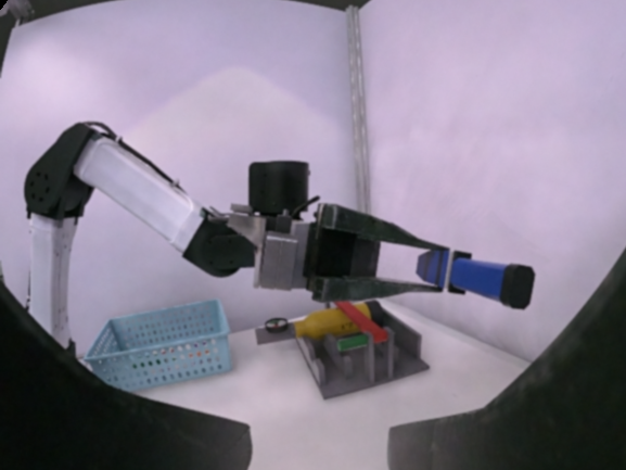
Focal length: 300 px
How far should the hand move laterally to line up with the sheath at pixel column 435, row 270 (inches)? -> Right 3.5 inches.
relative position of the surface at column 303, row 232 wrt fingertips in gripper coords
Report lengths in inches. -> Left 1.2 inches, then up 1.8 inches, then forward 7.5 inches.
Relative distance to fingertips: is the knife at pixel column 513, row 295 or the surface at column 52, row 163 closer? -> The knife at pixel column 513, row 295.
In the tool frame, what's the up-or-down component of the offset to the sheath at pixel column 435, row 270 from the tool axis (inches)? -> Up 0.4 inches.
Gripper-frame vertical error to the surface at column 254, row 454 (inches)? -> Down 9.1 inches.
